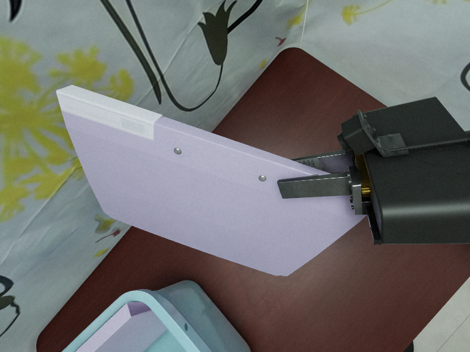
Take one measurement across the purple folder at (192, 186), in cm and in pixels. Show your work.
Actual size ≈ 31.9 cm
Endpoints: (73, 145), (338, 237)
Size in pixels = sqrt((338 - 73)^2 + (237 - 145)^2) = 281 px
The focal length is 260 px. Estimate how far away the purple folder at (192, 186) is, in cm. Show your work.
Depth = focal length * actual size / size in pixels = 260 * 31.9 / 281 = 29.5 cm
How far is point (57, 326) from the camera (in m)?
0.641
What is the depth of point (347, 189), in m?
0.234
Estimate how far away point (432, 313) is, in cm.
50.8
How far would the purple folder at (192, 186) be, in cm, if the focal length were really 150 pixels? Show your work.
Depth = focal length * actual size / size in pixels = 150 * 31.9 / 281 = 17.0 cm
